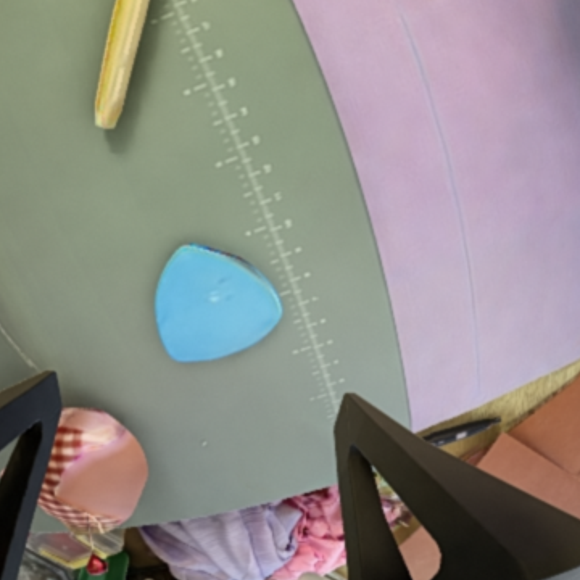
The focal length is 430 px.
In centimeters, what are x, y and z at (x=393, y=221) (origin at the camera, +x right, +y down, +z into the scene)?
(6.0, -3.8, 24.1)

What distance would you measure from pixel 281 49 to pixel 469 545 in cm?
13.1

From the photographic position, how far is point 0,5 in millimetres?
96

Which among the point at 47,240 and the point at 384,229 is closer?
the point at 47,240

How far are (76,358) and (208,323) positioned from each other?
0.058 meters

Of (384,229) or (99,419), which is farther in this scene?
(384,229)

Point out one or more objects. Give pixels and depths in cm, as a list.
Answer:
- red checked pincushion (94,459): 15.1 cm

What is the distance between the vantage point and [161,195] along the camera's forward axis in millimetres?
133

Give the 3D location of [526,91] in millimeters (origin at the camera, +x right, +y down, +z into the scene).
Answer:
(147, -115, 216)

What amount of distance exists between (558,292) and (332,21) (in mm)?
240

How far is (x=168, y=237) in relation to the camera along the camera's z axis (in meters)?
0.140

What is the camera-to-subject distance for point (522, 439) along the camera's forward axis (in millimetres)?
343

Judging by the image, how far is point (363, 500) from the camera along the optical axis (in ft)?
0.320

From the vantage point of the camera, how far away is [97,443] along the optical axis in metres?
0.155

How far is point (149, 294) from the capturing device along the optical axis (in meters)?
0.148

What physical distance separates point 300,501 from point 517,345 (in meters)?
0.216

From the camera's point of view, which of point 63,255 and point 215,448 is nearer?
point 63,255

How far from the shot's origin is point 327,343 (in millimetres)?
165
